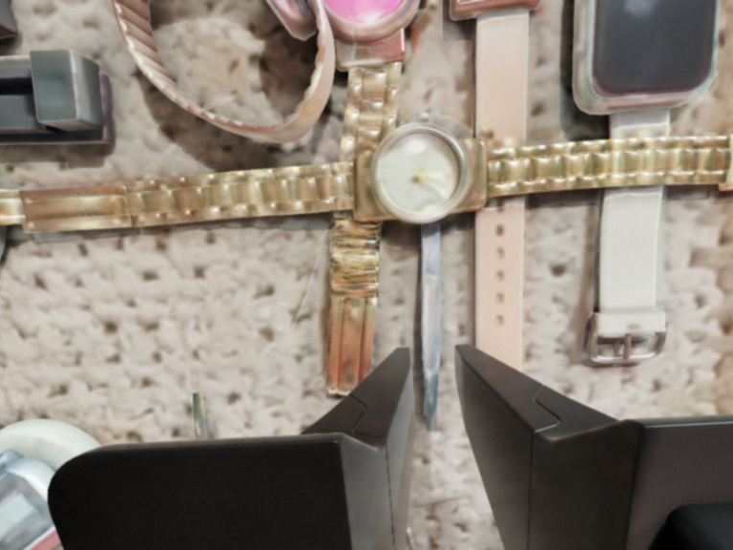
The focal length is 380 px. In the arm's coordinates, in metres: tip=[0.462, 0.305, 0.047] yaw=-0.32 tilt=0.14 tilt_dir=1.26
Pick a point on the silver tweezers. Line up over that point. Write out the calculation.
Silver tweezers: at (427, 282)
Going straight down, the gripper lands at: (428, 341)
Offset right in the image ≈ 0.002 m
Offset up in the image ≈ 0.021 m
Image right, in the arm's axes = (cos(yaw), sin(yaw)) = (cos(-0.32), sin(-0.32)) = (0.949, -0.315)
Image up, in the arm's axes = (-sin(yaw), cos(yaw)) = (0.315, 0.949)
Move = offset right × image right + offset up × image up = 0.002 × (0.949, -0.315) + 0.021 × (0.315, 0.949) = (0.009, 0.019) m
New position = tip + move = (0.462, 0.305) + (0.009, 0.019) = (0.471, 0.324) m
Length of the move = √(0.009² + 0.019²) = 0.021 m
Lined up before moving (within 0.02 m)? 0.021 ≥ 0.02, so no
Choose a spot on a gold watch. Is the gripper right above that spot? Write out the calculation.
Gold watch: at (427, 182)
Going straight down, the gripper lands at: (428, 341)
Offset right in the image ≈ 0.002 m
Offset up in the image ≈ 0.053 m
Image right, in the arm's axes = (cos(yaw), sin(yaw)) = (cos(-0.32), sin(-0.32)) = (0.949, -0.315)
Image up, in the arm's axes = (-sin(yaw), cos(yaw)) = (0.315, 0.949)
Move = offset right × image right + offset up × image up = 0.002 × (0.949, -0.315) + 0.053 × (0.315, 0.949) = (0.019, 0.050) m
New position = tip + move = (0.462, 0.305) + (0.019, 0.050) = (0.481, 0.355) m
Length of the move = √(0.019² + 0.050²) = 0.053 m
Lined up (within 0.02 m)? 0.053 ≥ 0.02, so no
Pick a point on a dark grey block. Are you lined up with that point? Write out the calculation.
Dark grey block: at (44, 103)
Going straight down, the gripper lands at: (428, 341)
Offset right in the image ≈ -0.113 m
Offset up in the image ≈ 0.084 m
Image right, in the arm's axes = (cos(yaw), sin(yaw)) = (cos(-0.32), sin(-0.32)) = (0.949, -0.315)
Image up, in the arm's axes = (-sin(yaw), cos(yaw)) = (0.315, 0.949)
Move = offset right × image right + offset up × image up = -0.113 × (0.949, -0.315) + 0.084 × (0.315, 0.949) = (-0.081, 0.115) m
New position = tip + move = (0.462, 0.305) + (-0.081, 0.115) = (0.381, 0.420) m
Length of the move = √((-0.081)² + 0.115²) = 0.141 m
Lined up (within 0.02 m)? 0.141 ≥ 0.02, so no
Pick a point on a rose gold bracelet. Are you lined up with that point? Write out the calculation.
Rose gold bracelet: at (132, 16)
Going straight down, the gripper lands at: (428, 341)
Offset right in the image ≈ -0.084 m
Offset up in the image ≈ 0.108 m
Image right, in the arm's axes = (cos(yaw), sin(yaw)) = (cos(-0.32), sin(-0.32)) = (0.949, -0.315)
Image up, in the arm's axes = (-sin(yaw), cos(yaw)) = (0.315, 0.949)
Move = offset right × image right + offset up × image up = -0.084 × (0.949, -0.315) + 0.108 × (0.315, 0.949) = (-0.046, 0.129) m
New position = tip + move = (0.462, 0.305) + (-0.046, 0.129) = (0.416, 0.434) m
Length of the move = √((-0.046)² + 0.129²) = 0.137 m
Lined up (within 0.02 m)? 0.137 ≥ 0.02, so no
